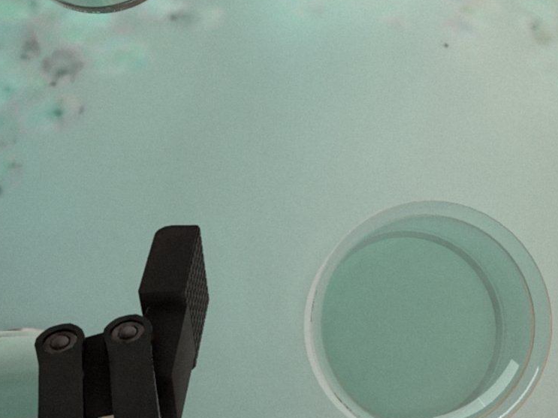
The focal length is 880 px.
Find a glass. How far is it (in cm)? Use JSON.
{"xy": [457, 356], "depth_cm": 18.4}
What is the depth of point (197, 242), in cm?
15.8
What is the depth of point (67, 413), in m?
0.124
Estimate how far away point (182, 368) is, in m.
0.143
